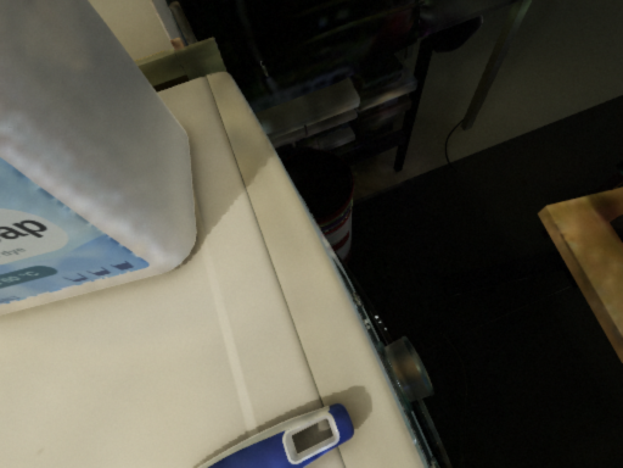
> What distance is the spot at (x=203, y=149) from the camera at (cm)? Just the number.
30.7
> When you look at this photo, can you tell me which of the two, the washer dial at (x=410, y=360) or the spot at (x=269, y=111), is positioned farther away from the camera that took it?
spot at (x=269, y=111)
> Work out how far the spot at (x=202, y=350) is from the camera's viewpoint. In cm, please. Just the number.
23.2
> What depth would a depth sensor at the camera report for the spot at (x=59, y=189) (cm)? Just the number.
15.8
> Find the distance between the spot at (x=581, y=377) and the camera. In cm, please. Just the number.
107.0
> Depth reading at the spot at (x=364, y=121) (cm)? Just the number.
107.6
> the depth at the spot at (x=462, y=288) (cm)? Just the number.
112.5
